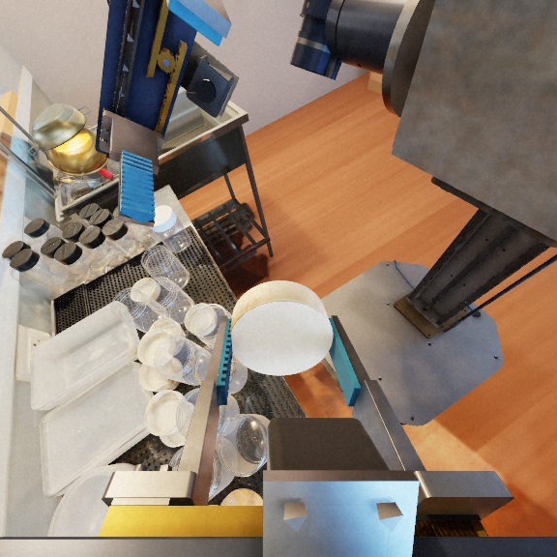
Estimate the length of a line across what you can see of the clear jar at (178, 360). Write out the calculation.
True span ≈ 6.0 cm
Opposite edges: (174, 379), (184, 337)
Apparent span = √((184 - 174)² + (379 - 337)²) = 43 px
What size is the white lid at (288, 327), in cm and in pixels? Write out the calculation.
True span ≈ 5.7 cm
Opposite edges: (231, 327), (331, 327)
Apparent span = 331 - 231 = 100 px
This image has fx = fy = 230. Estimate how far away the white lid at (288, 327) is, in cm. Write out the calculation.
Distance from the camera = focal length · true span / apparent span = 230 · 5.7 / 100 = 13.1 cm
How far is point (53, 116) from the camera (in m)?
0.74
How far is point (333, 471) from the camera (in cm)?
4.2
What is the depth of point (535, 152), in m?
0.22
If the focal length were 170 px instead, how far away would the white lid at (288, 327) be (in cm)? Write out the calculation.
Distance from the camera = focal length · true span / apparent span = 170 · 5.7 / 100 = 9.7 cm
